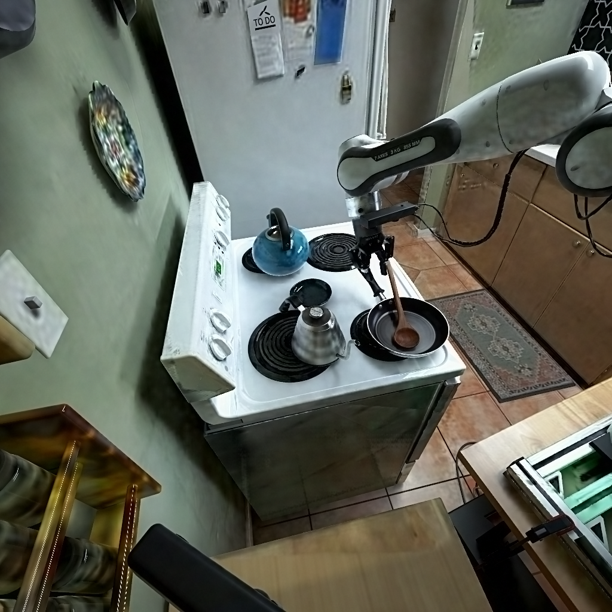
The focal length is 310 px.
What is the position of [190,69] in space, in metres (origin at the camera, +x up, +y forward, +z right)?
(0.780, 1.012, -0.382)

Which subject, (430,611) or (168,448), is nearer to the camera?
(430,611)

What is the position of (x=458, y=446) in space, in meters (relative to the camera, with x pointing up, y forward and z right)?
(-0.669, 1.462, 0.728)

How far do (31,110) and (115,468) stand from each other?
0.489 meters

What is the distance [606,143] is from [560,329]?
5.707ft

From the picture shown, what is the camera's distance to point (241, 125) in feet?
3.769

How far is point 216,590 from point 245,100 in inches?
51.02

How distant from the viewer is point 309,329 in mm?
718

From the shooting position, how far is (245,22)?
960mm

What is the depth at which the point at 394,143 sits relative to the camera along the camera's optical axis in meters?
0.555

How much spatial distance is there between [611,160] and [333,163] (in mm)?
1078

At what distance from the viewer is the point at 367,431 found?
879mm

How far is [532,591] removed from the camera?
39.66 inches

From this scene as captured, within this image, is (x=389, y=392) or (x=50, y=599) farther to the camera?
(x=389, y=392)

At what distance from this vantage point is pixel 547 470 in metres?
0.571

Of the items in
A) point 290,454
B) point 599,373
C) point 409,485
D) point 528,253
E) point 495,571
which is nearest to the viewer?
point 290,454

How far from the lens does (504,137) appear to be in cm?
47.1
